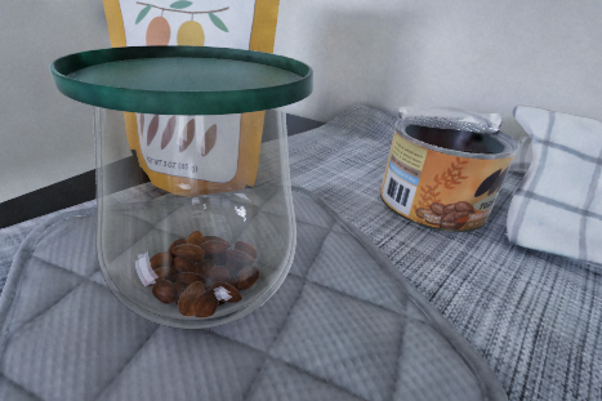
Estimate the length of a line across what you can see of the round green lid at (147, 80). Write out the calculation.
Physical size ≈ 7.7 cm
Edges: (54, 80), (313, 80)
Apparent size = 313 - 54 = 259 px
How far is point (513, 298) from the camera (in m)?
0.203
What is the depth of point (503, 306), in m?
0.197
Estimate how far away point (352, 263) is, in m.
0.205
